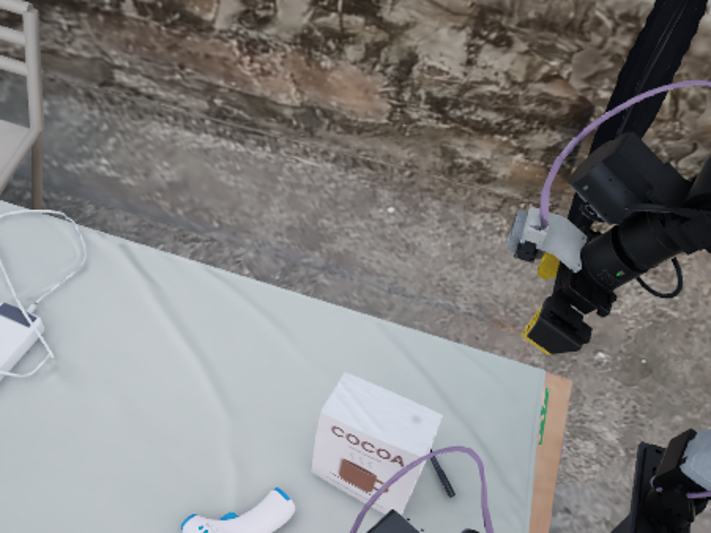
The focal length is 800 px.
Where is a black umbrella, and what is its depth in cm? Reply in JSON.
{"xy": [678, 19], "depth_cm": 146.0}
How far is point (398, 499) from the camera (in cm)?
104.4
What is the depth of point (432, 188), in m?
1.988
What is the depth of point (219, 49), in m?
1.869
